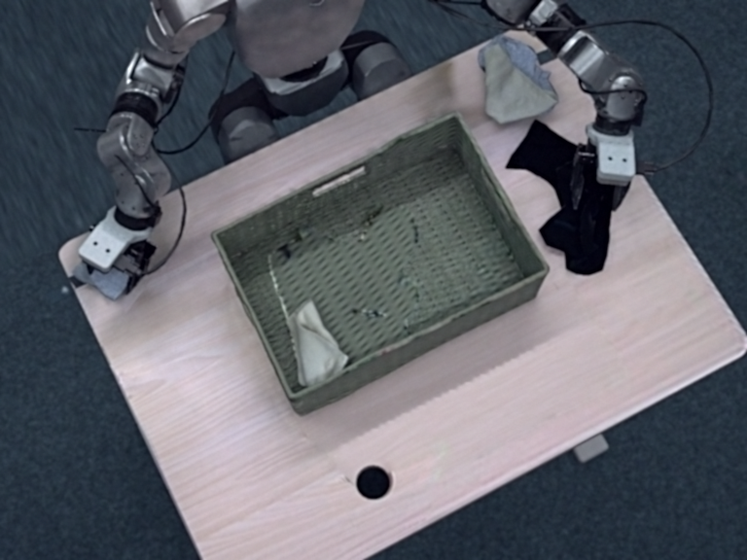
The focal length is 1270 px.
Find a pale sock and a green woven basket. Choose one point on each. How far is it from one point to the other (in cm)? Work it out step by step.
Pale sock: at (306, 337), depth ≈ 173.7 cm
Green woven basket: at (418, 231), depth ≈ 181.4 cm
Difference in the image plane ≈ 21.5 cm
Depth difference = 181.4 - 173.7 = 7.7 cm
Distance = √(difference in the image plane² + depth difference²) = √(21.5² + 7.7²) = 22.8 cm
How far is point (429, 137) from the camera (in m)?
1.774
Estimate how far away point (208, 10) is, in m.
1.555
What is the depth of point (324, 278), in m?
1.796
